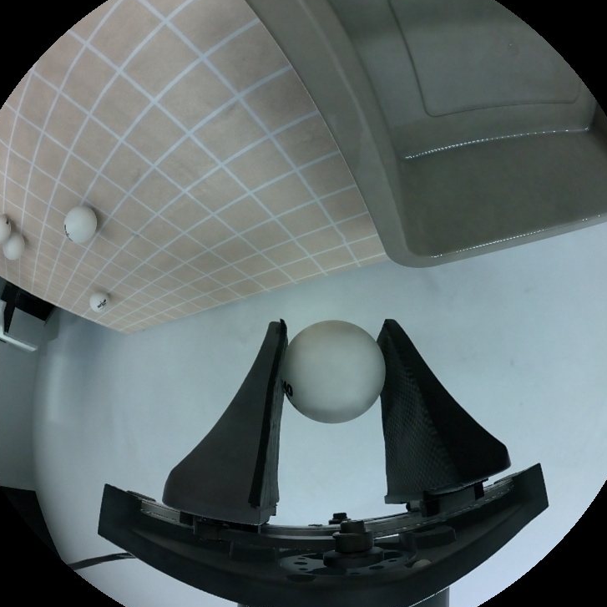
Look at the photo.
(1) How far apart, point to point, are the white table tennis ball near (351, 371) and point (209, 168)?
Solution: About 0.190 m.
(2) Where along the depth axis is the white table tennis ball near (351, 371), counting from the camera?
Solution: About 0.072 m.
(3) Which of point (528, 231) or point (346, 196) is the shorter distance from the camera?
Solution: Point (528, 231).
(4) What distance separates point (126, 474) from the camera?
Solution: About 0.392 m.
